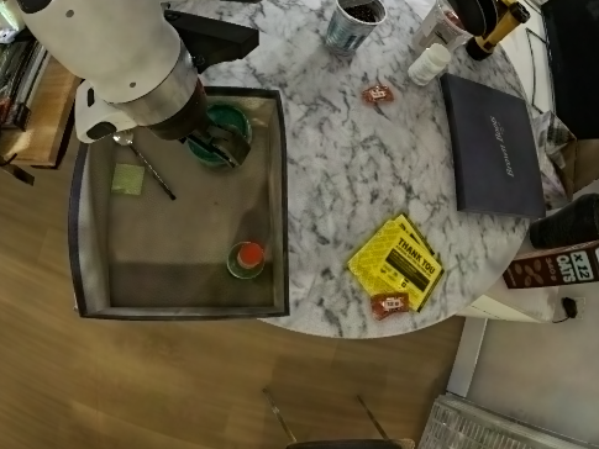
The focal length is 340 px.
Of the sticky note at pixel column 134, row 178 and the potted plant at pixel column 579, row 226, the more remote from the camera is the potted plant.
The distance from the camera to pixel column 478, row 194 is 62 centimetres.
Between pixel column 203, row 432 and pixel column 368, row 93, the distance is 126 centimetres.
How much farther pixel column 276, row 381 is than pixel column 305, row 101 from the camera: 61 centimetres.
Along the camera's viewing axis, the dark grey box lid at pixel column 502, row 147 is 66 centimetres out.
The white bottle at pixel column 420, row 72 and the dark grey box lid at pixel column 502, row 147 are 25 centimetres apart.
The white bottle at pixel column 420, row 72 lies at roughly 63 centimetres from the camera.
The distance of pixel column 410, row 234 from the potted plant at pixel column 579, row 226 is about 48 centimetres.
